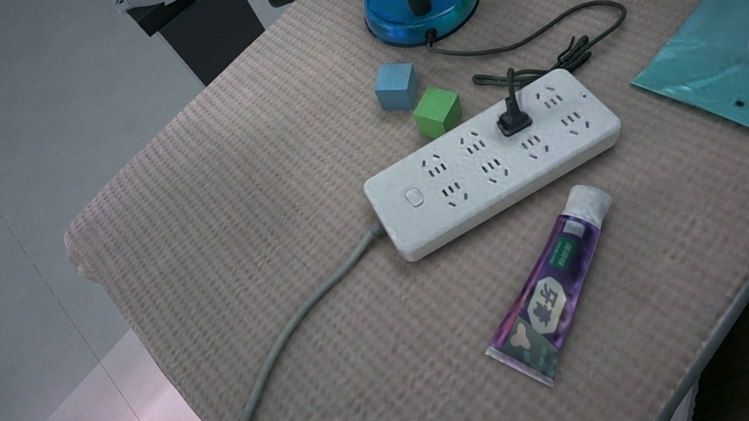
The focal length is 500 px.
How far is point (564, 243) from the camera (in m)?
0.393
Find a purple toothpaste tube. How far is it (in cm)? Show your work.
Position in the image: (538, 351)
Edge pixels: (519, 370), (592, 223)
Size in the image = sqrt((592 - 519)^2 + (370 - 223)^2) = 164 px
Actual size: about 12.9 cm
Depth = focal length * actual size / size in the image = 500 * 12.9 / 164 = 39.3 cm
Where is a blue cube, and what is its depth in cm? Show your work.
Position in the image: (390, 81)
Edge pixels: (396, 63), (396, 110)
Size in the image = 110 - 63 = 47 px
Actual size: about 4.9 cm
Depth = focal length * actual size / size in the image = 500 * 4.9 / 47 = 52.1 cm
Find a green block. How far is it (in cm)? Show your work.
Position in the image: (448, 112)
Edge pixels: (425, 135), (450, 91)
Size in the image = sqrt((450 - 425)^2 + (135 - 91)^2) = 51 px
Actual size: about 5.1 cm
Depth = focal length * actual size / size in the image = 500 * 5.1 / 51 = 50.0 cm
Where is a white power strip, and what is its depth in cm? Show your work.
Position in the image: (450, 185)
Edge pixels: (370, 232), (598, 98)
Size in the image = sqrt((598 - 370)^2 + (232 - 98)^2) = 264 px
Actual size: about 23.8 cm
Depth = focal length * actual size / size in the image = 500 * 23.8 / 264 = 45.1 cm
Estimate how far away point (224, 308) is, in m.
0.489
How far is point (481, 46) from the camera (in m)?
0.551
